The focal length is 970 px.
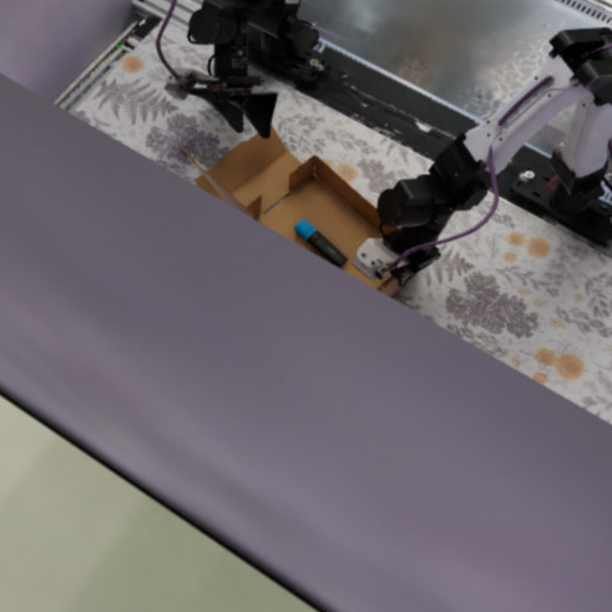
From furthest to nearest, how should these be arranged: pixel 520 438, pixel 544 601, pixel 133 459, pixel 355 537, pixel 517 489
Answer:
pixel 133 459, pixel 355 537, pixel 544 601, pixel 517 489, pixel 520 438

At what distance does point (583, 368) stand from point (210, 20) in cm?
81.0

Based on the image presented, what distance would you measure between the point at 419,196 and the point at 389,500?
0.63 meters

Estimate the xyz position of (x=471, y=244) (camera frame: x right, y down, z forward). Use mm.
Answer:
(284, -105, 1655)

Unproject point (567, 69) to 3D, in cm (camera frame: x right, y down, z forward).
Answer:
(35.1, -31.7, 128.1)

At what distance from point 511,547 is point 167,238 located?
359 mm

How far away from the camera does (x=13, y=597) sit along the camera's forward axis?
211.7 cm

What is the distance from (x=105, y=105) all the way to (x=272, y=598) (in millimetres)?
1104

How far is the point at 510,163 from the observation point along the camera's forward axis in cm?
172.9

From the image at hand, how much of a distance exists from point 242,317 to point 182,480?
0.65 meters

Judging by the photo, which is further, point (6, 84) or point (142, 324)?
point (142, 324)

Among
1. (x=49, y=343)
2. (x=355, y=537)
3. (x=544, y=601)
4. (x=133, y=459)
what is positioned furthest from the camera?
(x=133, y=459)

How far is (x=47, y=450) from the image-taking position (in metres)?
2.26

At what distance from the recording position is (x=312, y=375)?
719 millimetres

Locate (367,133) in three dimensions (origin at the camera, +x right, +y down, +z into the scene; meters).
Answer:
(0.112, -0.314, 1.755)

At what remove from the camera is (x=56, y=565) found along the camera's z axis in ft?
7.05

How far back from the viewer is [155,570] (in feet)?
7.05

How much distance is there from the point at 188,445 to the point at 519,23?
1183mm

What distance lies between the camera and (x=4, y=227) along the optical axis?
2.862 ft

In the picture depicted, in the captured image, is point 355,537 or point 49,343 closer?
point 355,537

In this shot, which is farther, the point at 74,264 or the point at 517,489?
the point at 74,264

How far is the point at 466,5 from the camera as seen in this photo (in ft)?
6.23

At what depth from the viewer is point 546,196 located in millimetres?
1673
